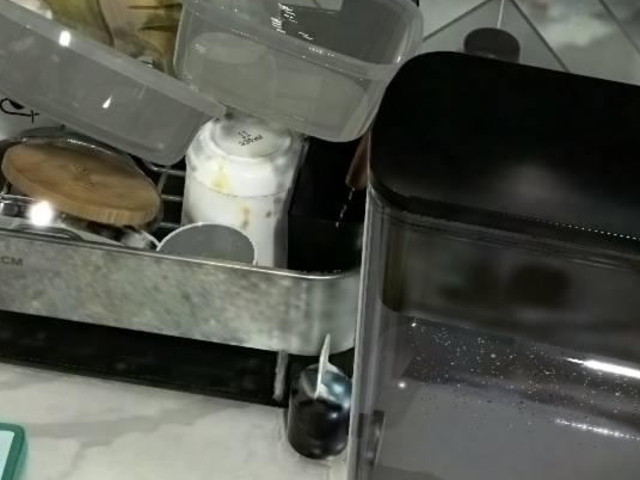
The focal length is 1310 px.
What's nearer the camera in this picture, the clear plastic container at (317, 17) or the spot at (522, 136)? the spot at (522, 136)
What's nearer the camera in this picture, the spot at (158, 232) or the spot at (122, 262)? the spot at (122, 262)
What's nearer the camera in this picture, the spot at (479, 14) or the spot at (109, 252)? the spot at (109, 252)
